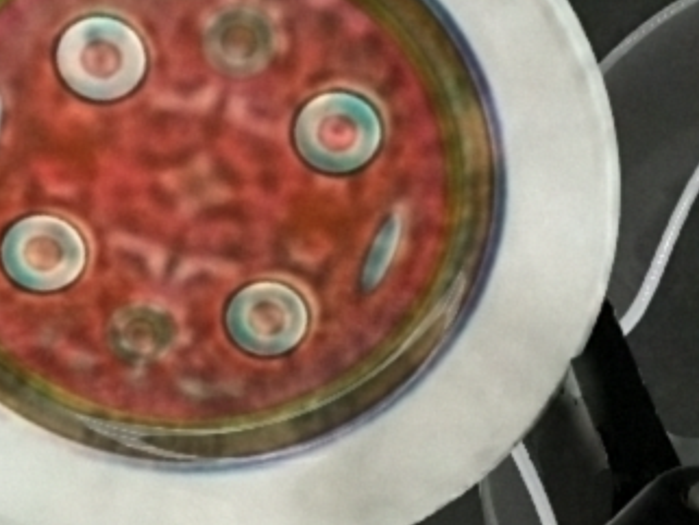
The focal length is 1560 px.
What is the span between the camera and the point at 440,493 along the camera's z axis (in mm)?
172

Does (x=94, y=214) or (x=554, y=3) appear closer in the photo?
(x=554, y=3)

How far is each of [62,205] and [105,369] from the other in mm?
20

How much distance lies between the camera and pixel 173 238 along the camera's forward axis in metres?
0.168

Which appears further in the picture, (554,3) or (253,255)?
(253,255)

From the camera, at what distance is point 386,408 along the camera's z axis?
0.176 meters

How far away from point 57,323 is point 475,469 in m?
0.049

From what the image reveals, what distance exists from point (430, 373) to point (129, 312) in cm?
3.4

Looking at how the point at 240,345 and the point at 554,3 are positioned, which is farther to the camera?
the point at 240,345

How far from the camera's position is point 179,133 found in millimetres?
163

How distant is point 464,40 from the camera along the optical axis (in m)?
0.157

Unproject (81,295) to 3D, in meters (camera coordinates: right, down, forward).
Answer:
(-0.029, 0.004, 0.171)

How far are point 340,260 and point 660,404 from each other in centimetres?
12.2

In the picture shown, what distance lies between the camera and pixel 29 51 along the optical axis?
6.20 inches

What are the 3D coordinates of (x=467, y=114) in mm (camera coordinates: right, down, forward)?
(12, -15, 162)

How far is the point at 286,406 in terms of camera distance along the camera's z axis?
177mm

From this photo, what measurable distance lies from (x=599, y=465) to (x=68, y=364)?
0.061 metres

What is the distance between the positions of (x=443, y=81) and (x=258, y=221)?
0.082 ft

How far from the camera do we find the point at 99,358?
174mm

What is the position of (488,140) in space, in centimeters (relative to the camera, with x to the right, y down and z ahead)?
(1.4, -1.3, 16.2)

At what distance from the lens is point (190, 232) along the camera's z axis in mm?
168
